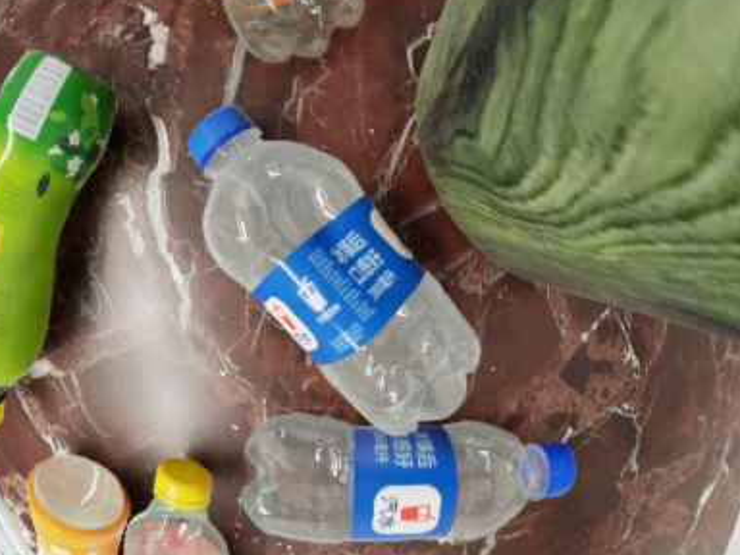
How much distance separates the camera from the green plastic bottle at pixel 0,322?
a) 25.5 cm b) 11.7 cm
b
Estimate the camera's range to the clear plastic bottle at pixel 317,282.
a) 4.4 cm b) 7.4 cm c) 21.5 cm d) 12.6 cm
d
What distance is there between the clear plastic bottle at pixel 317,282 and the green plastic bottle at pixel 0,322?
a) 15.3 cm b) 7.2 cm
a
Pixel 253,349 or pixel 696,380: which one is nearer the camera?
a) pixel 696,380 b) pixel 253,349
b
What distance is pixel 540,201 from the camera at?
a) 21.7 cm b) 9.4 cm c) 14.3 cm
b
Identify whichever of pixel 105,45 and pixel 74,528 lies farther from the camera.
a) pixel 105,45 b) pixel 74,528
a
